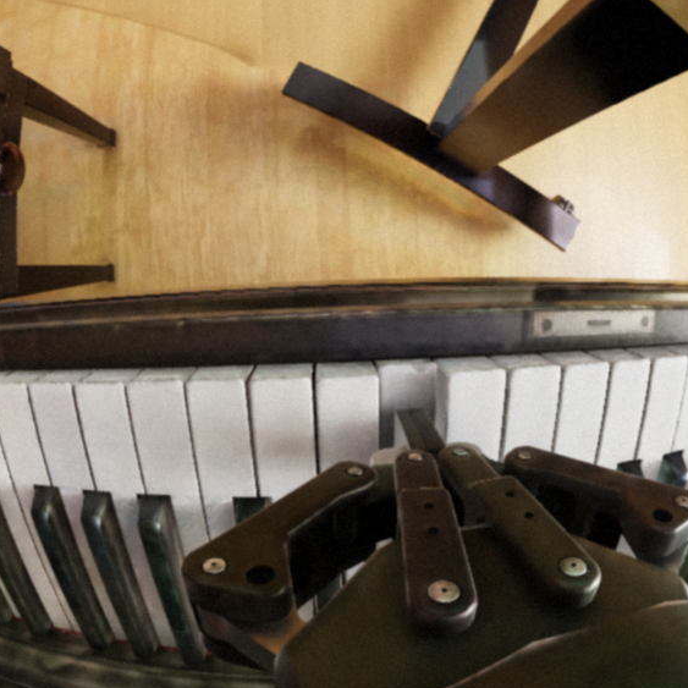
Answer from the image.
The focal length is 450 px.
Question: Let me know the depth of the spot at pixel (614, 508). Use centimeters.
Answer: 9.7 cm

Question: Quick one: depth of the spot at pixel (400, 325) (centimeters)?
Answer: 17.1 cm

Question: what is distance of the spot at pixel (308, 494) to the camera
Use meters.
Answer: 0.108 m

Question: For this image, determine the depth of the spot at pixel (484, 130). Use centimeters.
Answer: 55.1 cm

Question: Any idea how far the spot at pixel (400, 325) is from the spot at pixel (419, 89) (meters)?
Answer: 0.852 m

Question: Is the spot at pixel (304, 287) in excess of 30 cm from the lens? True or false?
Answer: false

